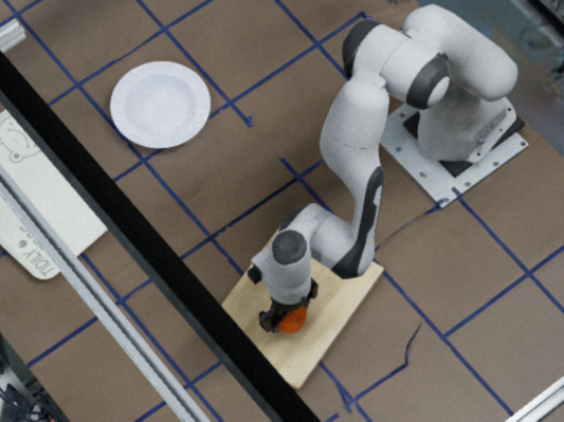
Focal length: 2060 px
The camera sees the white round plate near 144,113 at a depth of 15.0 ft.
The breadth of the white round plate near 144,113 is about 0.7 ft.
